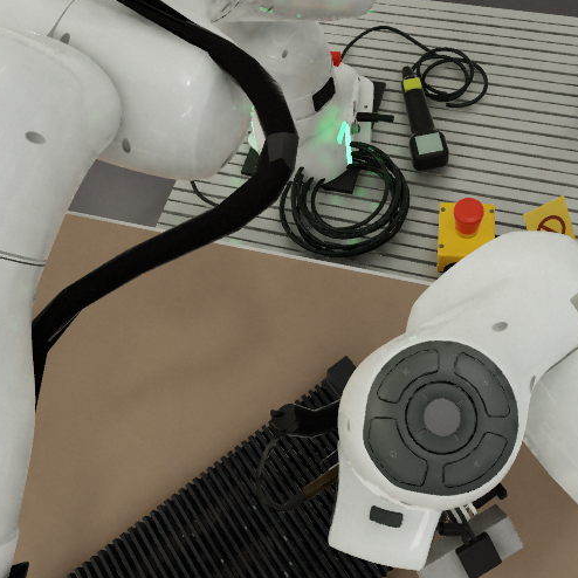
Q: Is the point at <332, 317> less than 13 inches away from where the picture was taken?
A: No
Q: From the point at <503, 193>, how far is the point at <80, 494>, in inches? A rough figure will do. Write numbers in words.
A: Twenty-five inches
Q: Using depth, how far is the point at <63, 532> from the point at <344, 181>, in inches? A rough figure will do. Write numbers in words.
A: Twenty-two inches
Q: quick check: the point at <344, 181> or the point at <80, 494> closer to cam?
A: The point at <80, 494>
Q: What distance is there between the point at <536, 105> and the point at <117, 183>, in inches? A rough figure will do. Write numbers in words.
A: Fifty-four inches
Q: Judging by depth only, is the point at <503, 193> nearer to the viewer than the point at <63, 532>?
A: No
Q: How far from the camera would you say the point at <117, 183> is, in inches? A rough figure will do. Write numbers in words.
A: Eighty inches
